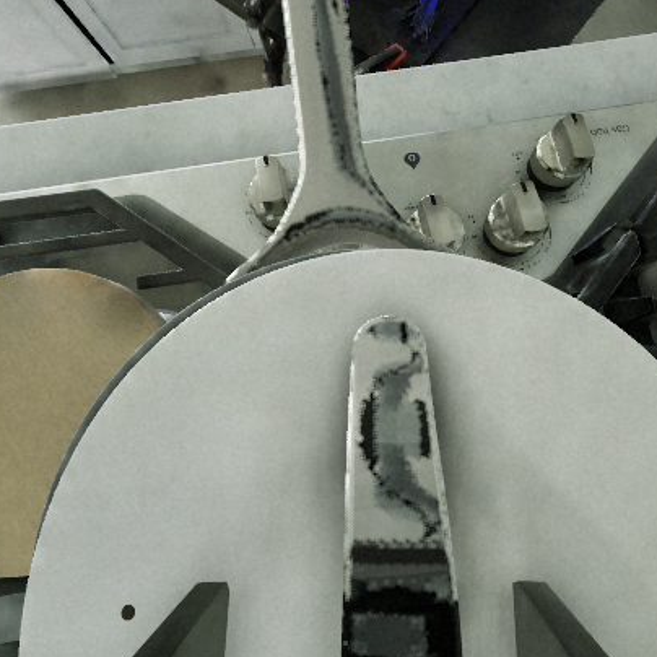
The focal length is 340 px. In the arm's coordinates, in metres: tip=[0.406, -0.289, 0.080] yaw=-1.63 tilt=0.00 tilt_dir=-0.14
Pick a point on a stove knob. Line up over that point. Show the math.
Stove knob: pixel (552, 160)
Going straight down, the gripper lands at: (371, 589)
Gap right in the image ≈ 0.136 m
Gap up in the image ≈ 0.210 m
Image right, in the arm's axes = (cos(yaw), sin(yaw)) = (cos(-1.63), sin(-1.63)) = (-0.059, -0.998)
Image up, in the arm's axes = (-sin(yaw), cos(yaw)) = (0.998, -0.059)
Move = gap right × image right + gap up × image up = 0.136 × (-0.059, -0.998) + 0.210 × (0.998, -0.059) = (0.202, -0.148) m
Target = tip + move = (0.406, -0.289) + (0.202, -0.148) = (0.608, -0.437) m
Distance to move = √(0.202² + (-0.148)²) = 0.250 m
Lined up before moving (within 0.02 m)? 0.250 ≥ 0.02, so no
